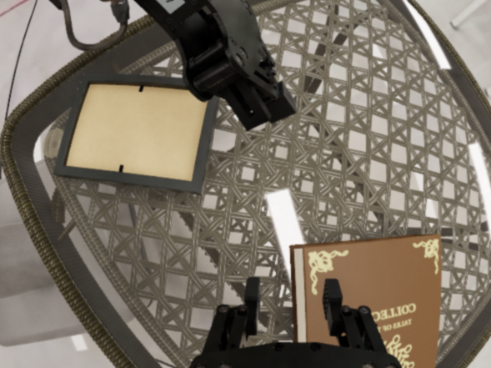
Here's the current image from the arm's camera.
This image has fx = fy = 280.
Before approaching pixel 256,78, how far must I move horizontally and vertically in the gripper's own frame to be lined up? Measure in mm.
Left by 20 mm, up by 120 mm
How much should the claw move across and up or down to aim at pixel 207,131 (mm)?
Left by 75 mm, up by 80 mm
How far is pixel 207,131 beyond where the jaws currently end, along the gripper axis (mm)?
About 120 mm
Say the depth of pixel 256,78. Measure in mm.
About 121 mm
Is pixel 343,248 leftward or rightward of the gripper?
Right
